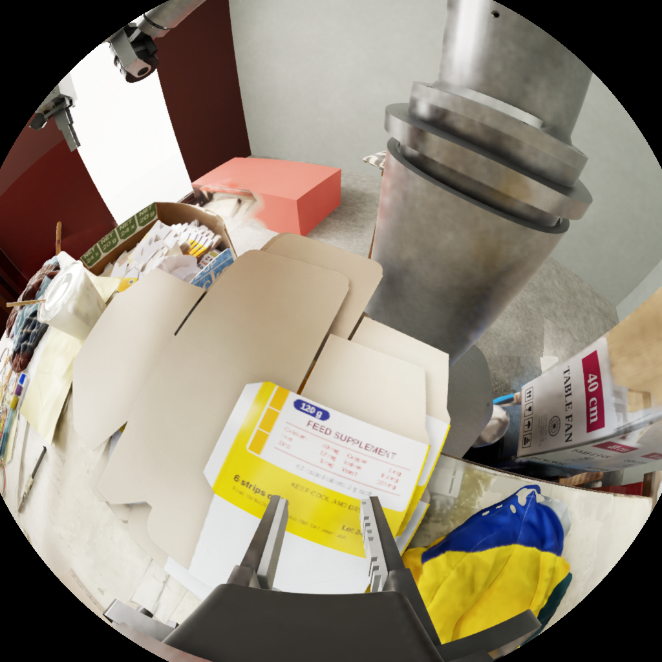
Operator: Pick the farther one: the spot at (x=324, y=310) or the spot at (x=138, y=272).
Robot: The spot at (x=138, y=272) is the farther one.
Operator: In the actual world, the spot at (x=239, y=531) is how far from the spot at (x=225, y=439)?
Robot: Around 53 mm.
Operator: Measure the spot at (x=324, y=310) to the spot at (x=404, y=236), straight line.
Robot: ~78 mm
Operator: Any idea how far the spot at (x=520, y=467) is from the spot at (x=450, y=218)?
Robot: Best guess: 674 mm.
Operator: which is deeper the spot at (x=225, y=439) or the spot at (x=520, y=467)
Robot: The spot at (x=520, y=467) is the more distant one.
Operator: Depth-wise, which is further back, the spot at (x=450, y=218) or the spot at (x=404, y=236)?
Robot: I'd go with the spot at (x=404, y=236).
